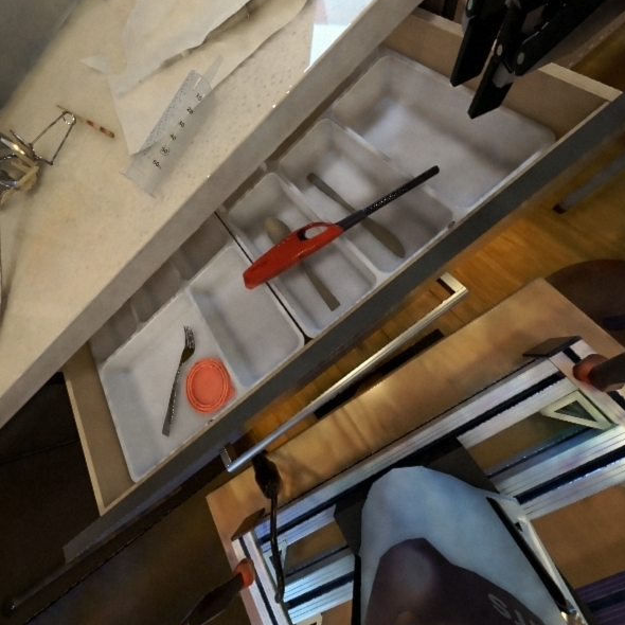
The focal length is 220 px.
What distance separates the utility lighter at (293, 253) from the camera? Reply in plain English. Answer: 0.302 m from the camera.
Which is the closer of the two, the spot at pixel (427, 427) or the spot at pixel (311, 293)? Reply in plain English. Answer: The spot at pixel (427, 427), by the look of it.
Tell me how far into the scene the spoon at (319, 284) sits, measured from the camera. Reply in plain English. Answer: Maybe 0.349 m.
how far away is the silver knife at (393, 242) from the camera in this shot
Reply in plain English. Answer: Roughly 0.330 m.
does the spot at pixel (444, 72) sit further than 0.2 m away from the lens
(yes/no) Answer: Yes
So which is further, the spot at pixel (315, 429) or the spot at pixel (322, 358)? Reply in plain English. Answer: The spot at pixel (315, 429) is further.
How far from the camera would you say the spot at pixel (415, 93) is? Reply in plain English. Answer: I'd estimate 0.338 m.
